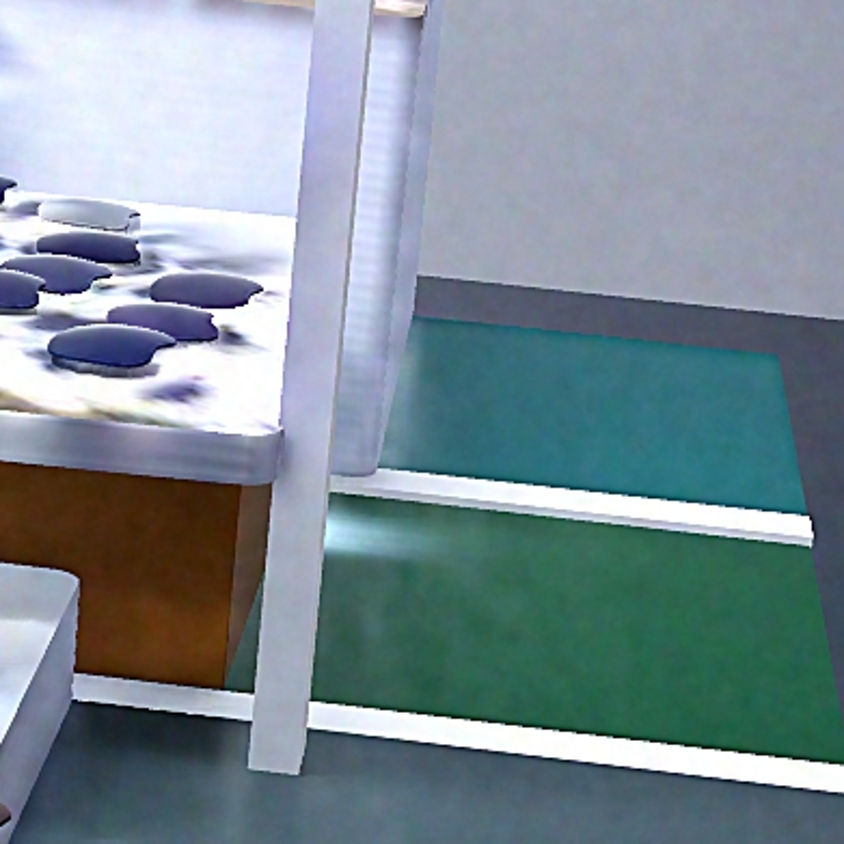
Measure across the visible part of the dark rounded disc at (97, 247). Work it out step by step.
True span ≈ 6.2 cm
Edge pixels: (37, 247), (135, 247)
Apparent span = 135 - 37 = 98 px
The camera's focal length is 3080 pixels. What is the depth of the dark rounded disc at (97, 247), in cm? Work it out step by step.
Depth = focal length * true span / apparent span = 3080 * 6.2 / 98 = 194.9 cm
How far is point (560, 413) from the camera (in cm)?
236.2
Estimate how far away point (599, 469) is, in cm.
223.6
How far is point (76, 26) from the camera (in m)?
2.107
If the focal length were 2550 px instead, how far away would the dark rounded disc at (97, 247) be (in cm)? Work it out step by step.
Depth = focal length * true span / apparent span = 2550 * 6.2 / 98 = 161.3 cm
